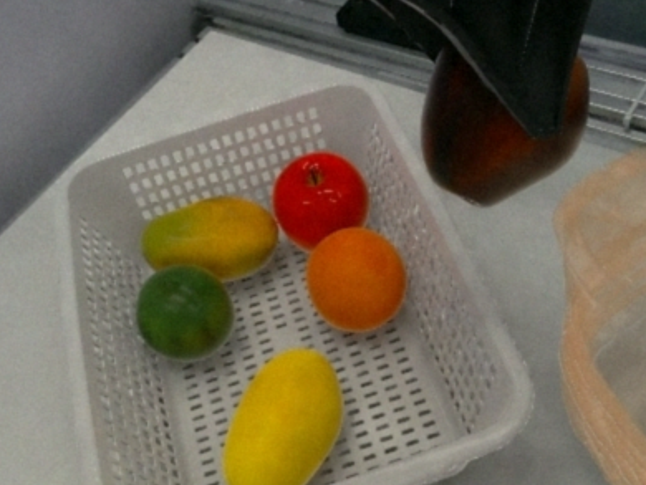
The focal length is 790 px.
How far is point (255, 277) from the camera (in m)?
0.659
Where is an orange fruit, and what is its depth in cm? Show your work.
Location: (348, 280)
Edges: (356, 228), (356, 332)
Size in the image = 332 - 228 = 104 px
Real size ≈ 7.6 cm
Depth = focal length × real size / size in the image = 790 × 7.6 / 104 = 57.7 cm
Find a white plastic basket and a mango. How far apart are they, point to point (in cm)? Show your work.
White plastic basket: pixel (342, 113), depth ≈ 64.1 cm
Mango: pixel (197, 237), depth ≈ 61.0 cm
Gap in the image plane ≈ 15.3 cm
Depth gap = 64.1 - 61.0 = 3.1 cm
Total distance = √(gap in the image plane² + depth gap²) = √(15.3² + 3.1²) = 15.6 cm
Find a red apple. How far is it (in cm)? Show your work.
Location: (313, 206)
Edges: (276, 218), (364, 177)
Size in the image = √((364 - 276)² + (218 - 177)²) = 97 px
Real size ≈ 7.7 cm
Depth = focal length × real size / size in the image = 790 × 7.7 / 97 = 62.7 cm
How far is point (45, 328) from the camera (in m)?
0.672
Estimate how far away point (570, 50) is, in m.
0.323
